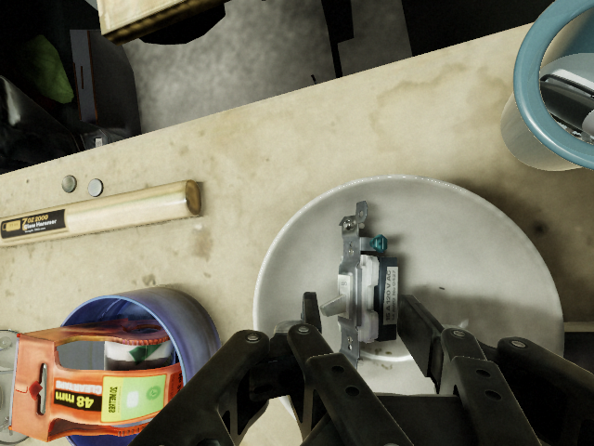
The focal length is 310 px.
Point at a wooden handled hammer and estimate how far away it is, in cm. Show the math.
Location: (102, 219)
Opposite edges: (96, 198), (102, 231)
Apparent size = sqrt((102 - 96)**2 + (231 - 198)**2) = 34 px
Actual size ~ 2.6 cm
Distance = focal length * actual size / apparent size = 310 * 2.6 / 34 = 23.7 cm
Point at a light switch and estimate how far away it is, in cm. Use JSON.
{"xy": [373, 291], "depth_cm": 16.7}
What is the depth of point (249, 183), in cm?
22.9
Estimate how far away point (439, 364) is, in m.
0.119
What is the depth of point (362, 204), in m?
0.171
